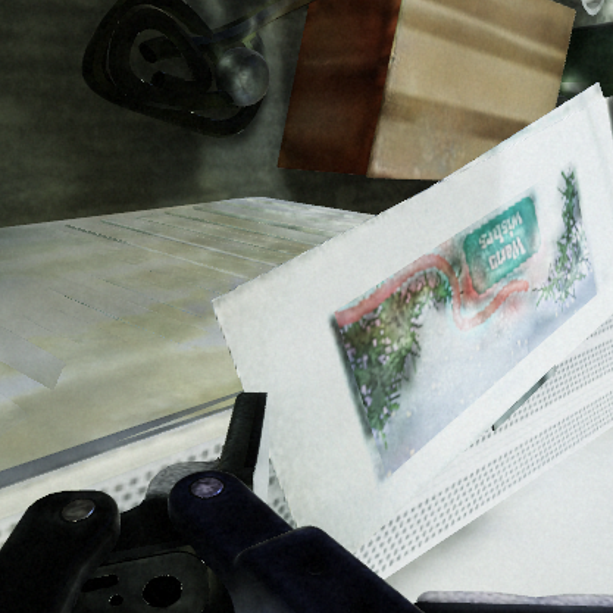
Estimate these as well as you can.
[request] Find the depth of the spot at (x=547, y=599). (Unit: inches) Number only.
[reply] 3.7
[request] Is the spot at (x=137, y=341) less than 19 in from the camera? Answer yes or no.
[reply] yes
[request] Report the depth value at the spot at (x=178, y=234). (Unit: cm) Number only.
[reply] 56.2
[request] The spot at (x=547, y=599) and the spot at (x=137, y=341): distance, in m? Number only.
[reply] 0.255
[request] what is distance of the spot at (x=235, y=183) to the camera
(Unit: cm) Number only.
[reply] 91.0
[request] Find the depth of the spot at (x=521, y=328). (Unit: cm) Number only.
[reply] 36.6
